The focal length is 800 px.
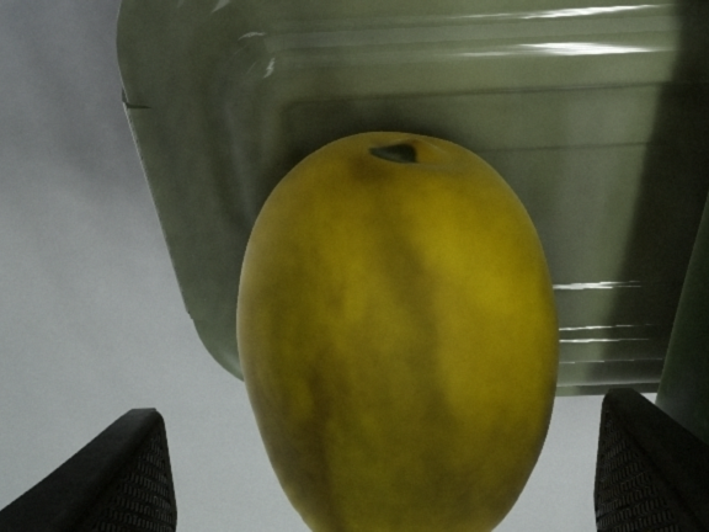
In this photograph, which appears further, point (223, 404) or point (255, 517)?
point (255, 517)

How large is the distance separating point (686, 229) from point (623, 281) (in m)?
0.015

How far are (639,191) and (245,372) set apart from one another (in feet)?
0.228

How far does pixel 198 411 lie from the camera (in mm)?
262

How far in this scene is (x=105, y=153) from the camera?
0.198 m

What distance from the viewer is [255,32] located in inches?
4.52

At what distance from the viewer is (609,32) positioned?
4.35 inches

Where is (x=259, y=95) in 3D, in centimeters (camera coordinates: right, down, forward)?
(-1.4, -2.5, 11.7)

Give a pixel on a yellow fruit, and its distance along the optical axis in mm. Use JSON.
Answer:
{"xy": [412, 232], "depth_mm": 93}

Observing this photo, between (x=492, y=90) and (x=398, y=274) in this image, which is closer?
(x=398, y=274)

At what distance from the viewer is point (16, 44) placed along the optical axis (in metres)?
0.180

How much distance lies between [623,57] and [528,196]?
0.028 m

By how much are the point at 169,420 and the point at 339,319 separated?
186mm

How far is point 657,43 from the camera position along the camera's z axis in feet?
0.362

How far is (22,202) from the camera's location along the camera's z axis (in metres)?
0.209

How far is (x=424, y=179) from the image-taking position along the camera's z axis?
0.319ft

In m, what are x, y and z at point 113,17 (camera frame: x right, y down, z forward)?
(-0.051, -0.053, 0.175)
